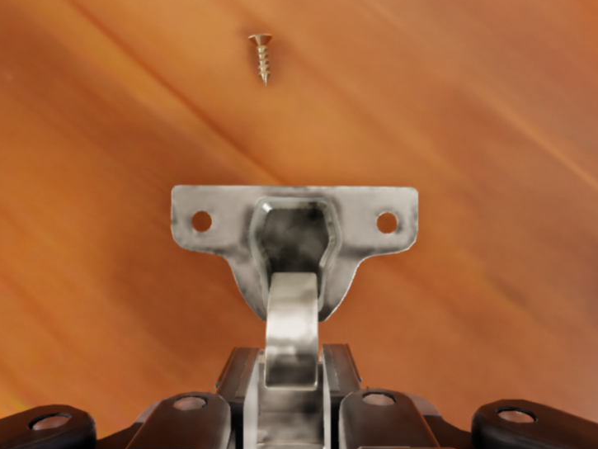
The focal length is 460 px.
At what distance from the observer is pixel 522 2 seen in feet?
0.50

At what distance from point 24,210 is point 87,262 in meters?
0.03

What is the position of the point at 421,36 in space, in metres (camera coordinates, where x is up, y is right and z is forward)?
(0.063, 0.041, 0.154)

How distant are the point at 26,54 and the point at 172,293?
9.4cm

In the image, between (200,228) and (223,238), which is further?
(200,228)

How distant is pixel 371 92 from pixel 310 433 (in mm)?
107

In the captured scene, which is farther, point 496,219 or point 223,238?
point 496,219

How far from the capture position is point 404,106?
0.506 feet

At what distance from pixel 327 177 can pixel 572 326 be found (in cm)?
9.7

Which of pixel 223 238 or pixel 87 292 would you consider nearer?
pixel 223 238

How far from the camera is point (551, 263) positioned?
15.5cm

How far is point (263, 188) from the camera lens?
0.390 feet

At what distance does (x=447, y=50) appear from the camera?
0.15 m

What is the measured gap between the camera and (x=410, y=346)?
15.5cm

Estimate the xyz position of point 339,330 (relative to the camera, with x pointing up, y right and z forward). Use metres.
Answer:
(-0.036, 0.014, 0.155)

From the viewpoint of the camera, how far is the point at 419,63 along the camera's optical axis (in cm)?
15.4

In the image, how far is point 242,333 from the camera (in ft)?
0.51
